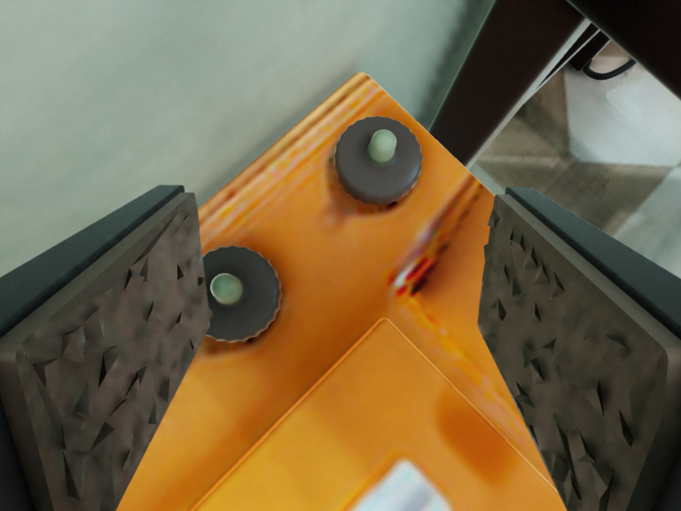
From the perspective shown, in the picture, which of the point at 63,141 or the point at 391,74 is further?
the point at 391,74

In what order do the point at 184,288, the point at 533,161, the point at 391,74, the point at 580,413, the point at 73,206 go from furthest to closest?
1. the point at 533,161
2. the point at 391,74
3. the point at 73,206
4. the point at 184,288
5. the point at 580,413

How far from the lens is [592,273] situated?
0.155 ft

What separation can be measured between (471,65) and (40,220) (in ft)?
0.745

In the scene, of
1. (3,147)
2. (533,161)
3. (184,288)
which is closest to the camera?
(184,288)

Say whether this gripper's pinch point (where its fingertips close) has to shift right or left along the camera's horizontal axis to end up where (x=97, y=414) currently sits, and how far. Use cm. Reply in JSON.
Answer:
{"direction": "left", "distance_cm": 2.4}

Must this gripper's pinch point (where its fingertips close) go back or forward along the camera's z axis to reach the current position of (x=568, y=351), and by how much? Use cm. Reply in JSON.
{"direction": "back", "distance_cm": 3.1}

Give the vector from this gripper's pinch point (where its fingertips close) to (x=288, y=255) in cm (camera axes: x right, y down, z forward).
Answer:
(-2.1, -0.1, 10.5)

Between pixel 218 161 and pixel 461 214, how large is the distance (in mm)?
98

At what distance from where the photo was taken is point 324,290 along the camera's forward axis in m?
0.184

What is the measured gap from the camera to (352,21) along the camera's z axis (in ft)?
0.573

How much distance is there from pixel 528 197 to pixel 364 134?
12.4 cm

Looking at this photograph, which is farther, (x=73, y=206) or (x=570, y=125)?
(x=570, y=125)

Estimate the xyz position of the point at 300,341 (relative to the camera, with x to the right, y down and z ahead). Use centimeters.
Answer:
(-1.5, 3.3, 18.0)

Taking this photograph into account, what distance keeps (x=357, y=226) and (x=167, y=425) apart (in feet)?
0.333

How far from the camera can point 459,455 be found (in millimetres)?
170

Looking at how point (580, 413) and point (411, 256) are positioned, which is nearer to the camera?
point (580, 413)

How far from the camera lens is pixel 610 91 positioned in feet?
2.138

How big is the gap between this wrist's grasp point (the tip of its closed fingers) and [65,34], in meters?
0.070

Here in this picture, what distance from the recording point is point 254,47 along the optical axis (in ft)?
0.463

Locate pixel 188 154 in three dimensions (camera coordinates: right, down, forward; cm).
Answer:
(-5.1, -3.4, 16.0)

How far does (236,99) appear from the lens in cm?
15.6

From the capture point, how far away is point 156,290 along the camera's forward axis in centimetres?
6.1

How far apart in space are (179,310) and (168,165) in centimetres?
10.0

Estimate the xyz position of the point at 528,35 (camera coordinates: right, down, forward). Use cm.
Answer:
(8.8, -10.3, 22.1)

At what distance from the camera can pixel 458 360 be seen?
0.181m

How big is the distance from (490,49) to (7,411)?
0.856 feet
